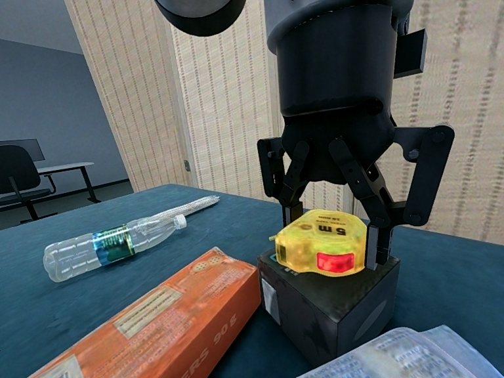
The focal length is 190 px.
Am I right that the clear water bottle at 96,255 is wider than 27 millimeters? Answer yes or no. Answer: Yes
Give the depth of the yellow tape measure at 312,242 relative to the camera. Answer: 151 millimeters
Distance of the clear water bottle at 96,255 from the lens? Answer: 326 millimeters
